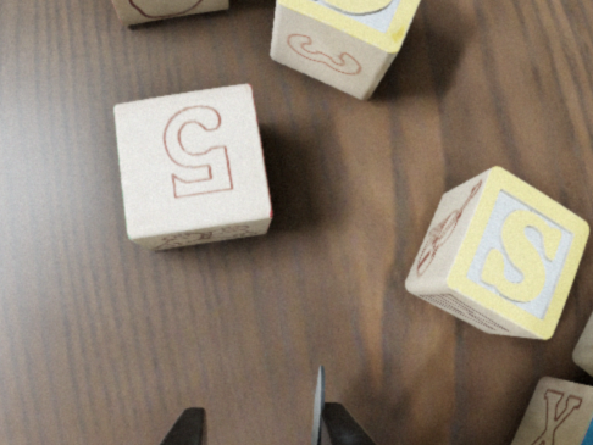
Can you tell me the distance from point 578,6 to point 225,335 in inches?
6.22

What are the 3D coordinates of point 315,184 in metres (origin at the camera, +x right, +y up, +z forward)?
(0.005, 0.010, 0.140)

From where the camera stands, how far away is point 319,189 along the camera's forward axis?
140 millimetres

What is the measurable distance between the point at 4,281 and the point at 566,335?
15.9 cm

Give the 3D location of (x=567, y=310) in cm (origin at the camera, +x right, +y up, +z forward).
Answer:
(8.0, -2.4, 14.3)

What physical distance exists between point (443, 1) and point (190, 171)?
0.099 meters

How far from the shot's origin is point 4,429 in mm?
122

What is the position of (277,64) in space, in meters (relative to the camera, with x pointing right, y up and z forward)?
(-0.005, 0.044, 0.144)

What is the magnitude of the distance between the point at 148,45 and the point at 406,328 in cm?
10.4

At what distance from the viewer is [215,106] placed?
0.111 m

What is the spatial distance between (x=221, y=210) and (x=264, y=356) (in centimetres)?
4.4

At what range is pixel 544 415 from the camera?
0.127m

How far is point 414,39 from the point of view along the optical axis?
0.492ft

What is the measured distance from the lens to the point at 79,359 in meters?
0.127

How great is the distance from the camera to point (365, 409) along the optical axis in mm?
133

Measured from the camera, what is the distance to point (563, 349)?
0.141 metres

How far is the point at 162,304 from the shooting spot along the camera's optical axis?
132 millimetres
